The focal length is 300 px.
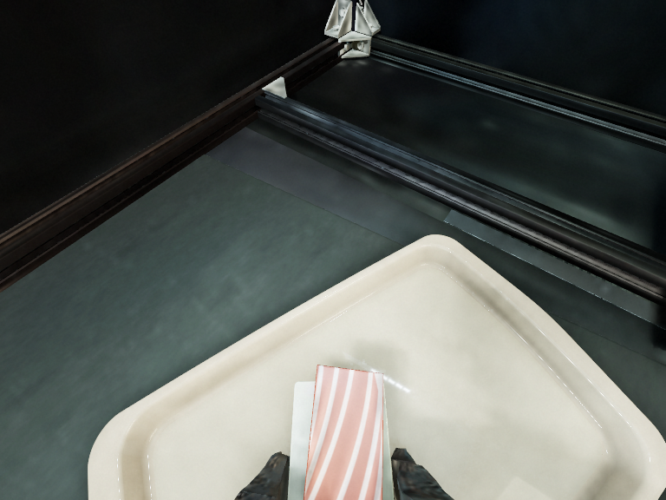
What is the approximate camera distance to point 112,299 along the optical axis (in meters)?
0.180

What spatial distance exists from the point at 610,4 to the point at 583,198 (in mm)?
178

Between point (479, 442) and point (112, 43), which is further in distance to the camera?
point (112, 43)

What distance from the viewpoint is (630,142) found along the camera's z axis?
27.0 centimetres

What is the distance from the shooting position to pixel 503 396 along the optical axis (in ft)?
0.487

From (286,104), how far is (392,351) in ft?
0.761

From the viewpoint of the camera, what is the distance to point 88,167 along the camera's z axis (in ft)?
0.710

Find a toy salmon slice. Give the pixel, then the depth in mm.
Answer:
(354, 404), 107 mm

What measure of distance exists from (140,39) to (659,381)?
0.370m

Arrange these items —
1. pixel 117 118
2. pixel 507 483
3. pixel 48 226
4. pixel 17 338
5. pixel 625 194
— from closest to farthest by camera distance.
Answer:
pixel 507 483 < pixel 17 338 < pixel 48 226 < pixel 117 118 < pixel 625 194

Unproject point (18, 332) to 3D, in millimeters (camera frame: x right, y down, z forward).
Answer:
(-178, 47, 169)

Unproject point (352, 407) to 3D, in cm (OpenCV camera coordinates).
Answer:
(0.7, 5.6, 10.7)

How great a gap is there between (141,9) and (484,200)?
0.849ft

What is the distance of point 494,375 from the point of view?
154 millimetres

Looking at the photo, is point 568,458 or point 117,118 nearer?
point 568,458

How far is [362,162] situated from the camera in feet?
0.811

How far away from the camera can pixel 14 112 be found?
16.9 cm

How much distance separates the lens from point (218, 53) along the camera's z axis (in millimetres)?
252
